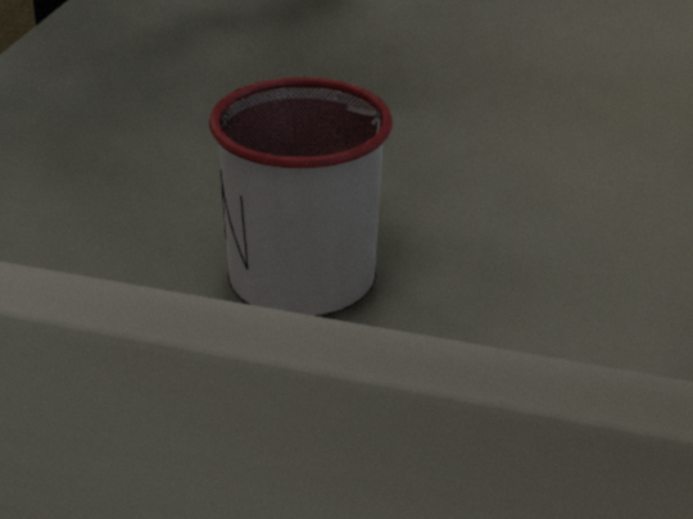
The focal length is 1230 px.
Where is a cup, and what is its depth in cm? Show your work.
Pixel: (272, 181)
Edge pixels: (222, 186), (378, 203)
Apparent size = sqrt((378 - 222)**2 + (203 - 186)**2) = 157 px
Real size ~ 8.0 cm
Depth = focal length * real size / apparent size = 1230 * 8.0 / 157 = 62.7 cm
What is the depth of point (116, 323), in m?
0.269
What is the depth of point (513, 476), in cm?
25.4
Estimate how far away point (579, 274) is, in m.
0.671
